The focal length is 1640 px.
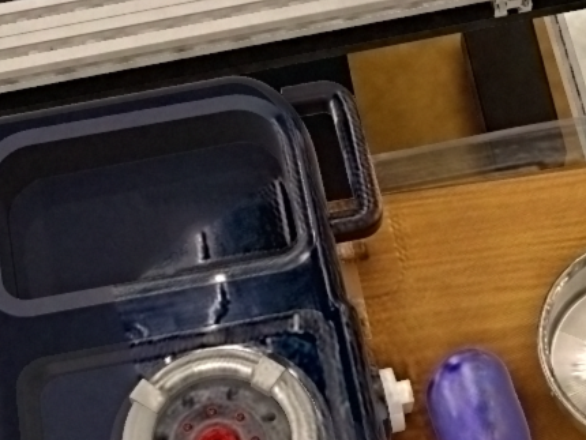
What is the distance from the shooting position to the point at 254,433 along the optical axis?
68.1 centimetres

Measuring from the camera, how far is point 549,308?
711mm

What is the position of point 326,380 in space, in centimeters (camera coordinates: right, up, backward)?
(1.4, -6.8, -69.2)

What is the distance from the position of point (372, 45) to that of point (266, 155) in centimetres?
12.4

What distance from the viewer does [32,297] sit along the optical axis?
74.8cm

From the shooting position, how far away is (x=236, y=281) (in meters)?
0.711

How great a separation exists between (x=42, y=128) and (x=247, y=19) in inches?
5.11

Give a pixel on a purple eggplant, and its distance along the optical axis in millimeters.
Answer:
(464, 416), 686 millimeters

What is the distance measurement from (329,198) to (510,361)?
0.409 m

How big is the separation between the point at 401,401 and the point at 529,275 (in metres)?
0.097

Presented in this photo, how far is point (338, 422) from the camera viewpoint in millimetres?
683

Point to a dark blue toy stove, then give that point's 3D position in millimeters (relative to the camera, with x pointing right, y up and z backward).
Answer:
(161, 264), at (-60, -21, -750)

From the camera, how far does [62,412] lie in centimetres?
69.3

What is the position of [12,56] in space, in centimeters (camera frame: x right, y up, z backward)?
(-13.9, 8.1, -82.5)

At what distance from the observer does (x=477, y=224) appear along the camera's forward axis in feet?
2.505

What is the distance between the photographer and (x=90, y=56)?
0.817 metres
